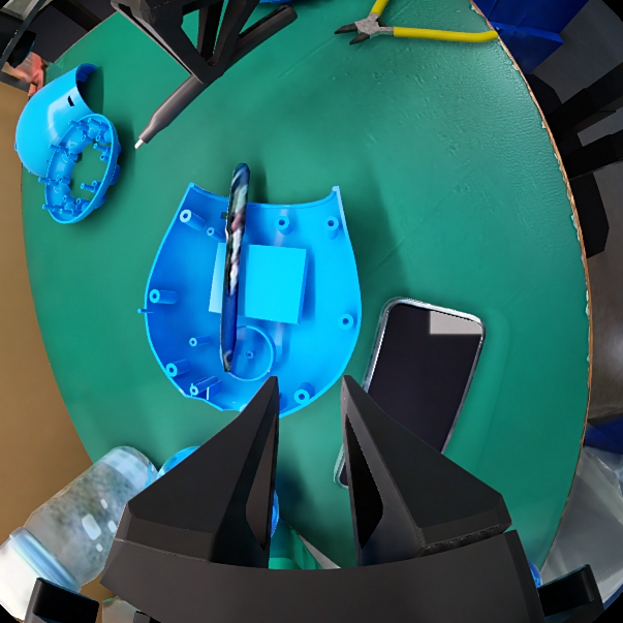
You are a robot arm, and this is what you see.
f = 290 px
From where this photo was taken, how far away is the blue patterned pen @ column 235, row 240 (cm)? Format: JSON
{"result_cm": 18.1}
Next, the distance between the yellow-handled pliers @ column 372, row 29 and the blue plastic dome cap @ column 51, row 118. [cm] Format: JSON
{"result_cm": 32.5}
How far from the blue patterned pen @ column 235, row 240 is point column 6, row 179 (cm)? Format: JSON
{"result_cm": 37.7}
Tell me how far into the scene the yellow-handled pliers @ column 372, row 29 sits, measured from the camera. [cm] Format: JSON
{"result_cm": 16.0}
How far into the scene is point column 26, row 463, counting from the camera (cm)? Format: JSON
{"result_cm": 18.1}
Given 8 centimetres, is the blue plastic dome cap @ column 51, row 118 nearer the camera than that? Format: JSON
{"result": false}
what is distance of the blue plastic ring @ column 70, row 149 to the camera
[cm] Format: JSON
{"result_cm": 20.2}
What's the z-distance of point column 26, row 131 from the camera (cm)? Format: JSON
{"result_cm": 16.4}
